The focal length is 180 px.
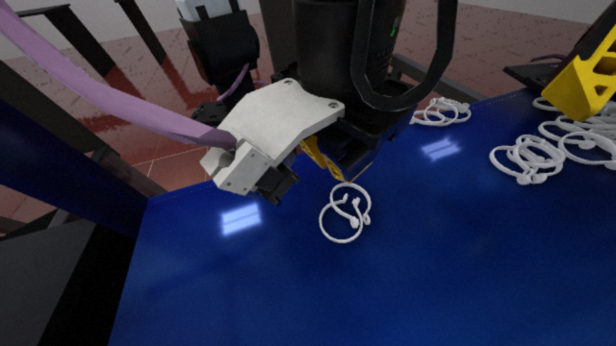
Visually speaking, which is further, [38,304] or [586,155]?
[586,155]

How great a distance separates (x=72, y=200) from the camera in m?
0.186

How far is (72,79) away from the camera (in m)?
0.049

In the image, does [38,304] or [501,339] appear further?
[38,304]

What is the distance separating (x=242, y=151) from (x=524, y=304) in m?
0.237

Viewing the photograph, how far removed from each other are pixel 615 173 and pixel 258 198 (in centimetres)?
39.3

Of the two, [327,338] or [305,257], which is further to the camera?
[305,257]

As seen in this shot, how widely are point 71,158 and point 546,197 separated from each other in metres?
0.476

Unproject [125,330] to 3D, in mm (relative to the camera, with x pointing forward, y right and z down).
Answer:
(154, -155, 134)

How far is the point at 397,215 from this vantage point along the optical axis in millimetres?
197

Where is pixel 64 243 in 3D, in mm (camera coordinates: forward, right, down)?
(205, -274, 80)

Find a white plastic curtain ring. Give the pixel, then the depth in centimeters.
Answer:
(354, 223), 18.2 centimeters

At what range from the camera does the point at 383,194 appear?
215mm

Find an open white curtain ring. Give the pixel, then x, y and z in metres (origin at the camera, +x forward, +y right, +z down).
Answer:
(555, 155), at (0.213, 0.291, -0.021)

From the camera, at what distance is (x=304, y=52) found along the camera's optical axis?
96 mm

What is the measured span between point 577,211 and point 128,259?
21.74 inches

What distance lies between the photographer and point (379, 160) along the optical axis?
0.817ft

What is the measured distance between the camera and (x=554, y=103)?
139mm

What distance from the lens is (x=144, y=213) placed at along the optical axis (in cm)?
22.7
